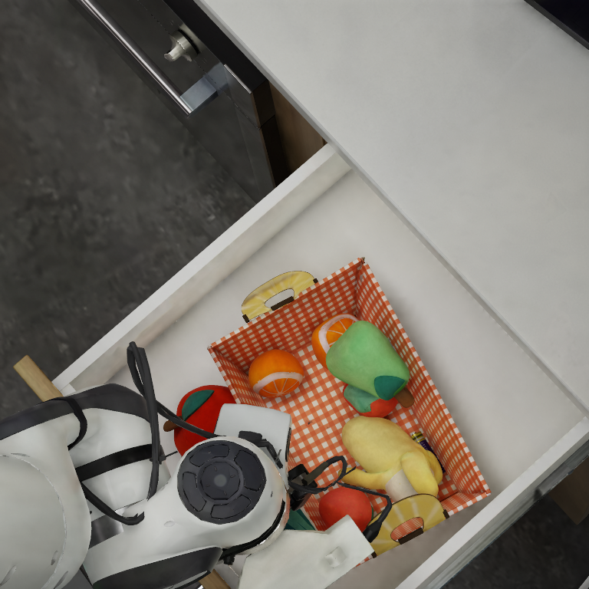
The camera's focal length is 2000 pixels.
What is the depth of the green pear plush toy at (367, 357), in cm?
197.6
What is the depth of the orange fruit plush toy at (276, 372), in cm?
207.4
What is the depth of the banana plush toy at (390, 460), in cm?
201.9
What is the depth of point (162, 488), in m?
1.618
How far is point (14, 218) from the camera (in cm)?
289.7
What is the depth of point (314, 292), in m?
2.000
